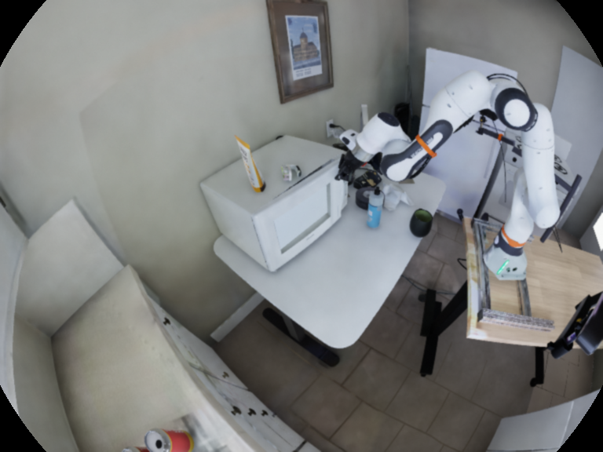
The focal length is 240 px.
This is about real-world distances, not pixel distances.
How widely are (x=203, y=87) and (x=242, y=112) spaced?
0.736 ft

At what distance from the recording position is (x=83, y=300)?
62.4 cm

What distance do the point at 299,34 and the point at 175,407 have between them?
1.547 meters

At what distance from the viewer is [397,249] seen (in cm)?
95.1

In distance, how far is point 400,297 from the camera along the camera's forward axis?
5.101 feet

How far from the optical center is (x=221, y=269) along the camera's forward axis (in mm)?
1230

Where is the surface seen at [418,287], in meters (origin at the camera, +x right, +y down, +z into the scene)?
(0.878, 0.464, 1.581)

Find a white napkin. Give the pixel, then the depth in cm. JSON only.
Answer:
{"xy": [392, 198], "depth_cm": 116.5}

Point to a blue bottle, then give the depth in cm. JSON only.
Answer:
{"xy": [376, 213], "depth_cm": 98.8}

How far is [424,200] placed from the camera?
1162mm

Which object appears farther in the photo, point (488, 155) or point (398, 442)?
point (488, 155)

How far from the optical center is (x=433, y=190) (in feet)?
4.000

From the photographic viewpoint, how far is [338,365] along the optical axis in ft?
4.183

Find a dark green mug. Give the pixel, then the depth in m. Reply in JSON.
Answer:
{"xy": [416, 224], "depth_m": 0.924}

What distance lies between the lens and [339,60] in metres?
1.234

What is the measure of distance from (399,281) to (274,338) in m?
1.007

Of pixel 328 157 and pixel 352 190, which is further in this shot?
pixel 352 190

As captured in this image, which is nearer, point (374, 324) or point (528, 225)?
point (528, 225)

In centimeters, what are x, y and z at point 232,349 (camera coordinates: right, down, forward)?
(-47.3, 84.3, 140.2)

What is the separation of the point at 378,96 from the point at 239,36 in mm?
1472
